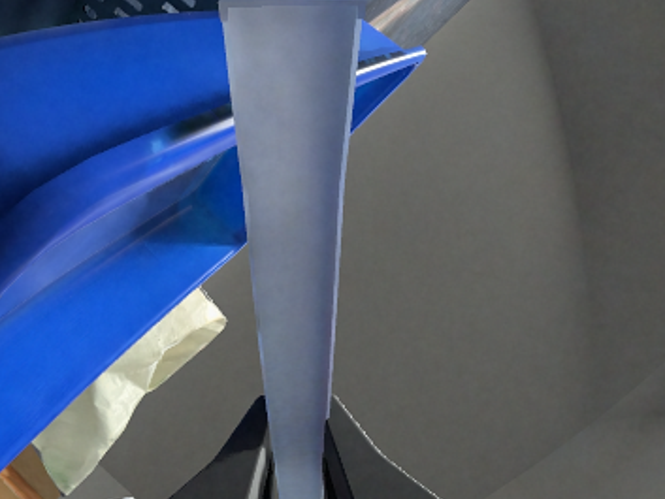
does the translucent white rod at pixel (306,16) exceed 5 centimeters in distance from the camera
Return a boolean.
False
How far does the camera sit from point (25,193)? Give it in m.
0.091 meters
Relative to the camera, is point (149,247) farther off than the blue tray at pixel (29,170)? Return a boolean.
True
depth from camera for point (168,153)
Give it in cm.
10.8 centimeters
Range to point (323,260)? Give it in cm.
6.2 centimeters
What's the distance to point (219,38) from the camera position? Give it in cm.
19.8 centimeters
